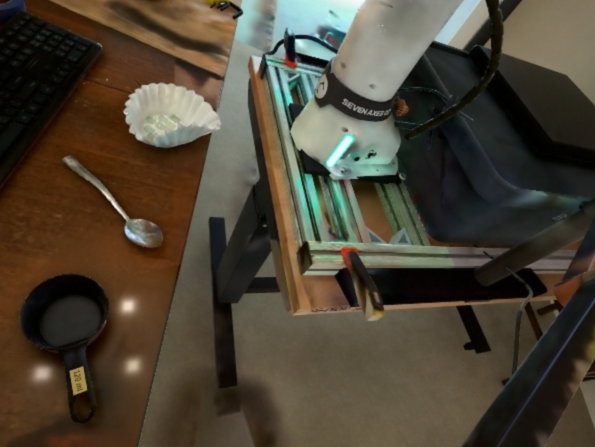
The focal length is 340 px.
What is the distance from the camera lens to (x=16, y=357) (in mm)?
356

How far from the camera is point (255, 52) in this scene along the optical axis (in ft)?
7.443

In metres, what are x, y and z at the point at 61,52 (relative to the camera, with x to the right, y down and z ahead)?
(-0.418, -0.302, 0.583)

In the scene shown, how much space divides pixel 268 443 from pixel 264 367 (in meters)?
0.225

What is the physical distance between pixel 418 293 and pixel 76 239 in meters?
0.503

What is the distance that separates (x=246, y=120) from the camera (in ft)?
6.107

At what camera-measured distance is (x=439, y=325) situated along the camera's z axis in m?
1.588

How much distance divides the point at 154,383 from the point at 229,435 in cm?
28.3

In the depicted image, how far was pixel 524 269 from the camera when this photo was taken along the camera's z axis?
668 millimetres

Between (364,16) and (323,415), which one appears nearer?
(364,16)

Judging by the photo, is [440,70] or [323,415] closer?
[440,70]

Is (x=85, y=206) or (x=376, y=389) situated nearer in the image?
(x=85, y=206)

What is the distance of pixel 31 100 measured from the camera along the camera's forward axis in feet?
1.681

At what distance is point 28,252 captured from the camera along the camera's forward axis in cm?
41.4

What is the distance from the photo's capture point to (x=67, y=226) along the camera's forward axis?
0.449 m

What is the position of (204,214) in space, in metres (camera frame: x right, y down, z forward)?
(-0.400, -0.039, 1.435)

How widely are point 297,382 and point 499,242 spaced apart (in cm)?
83.8
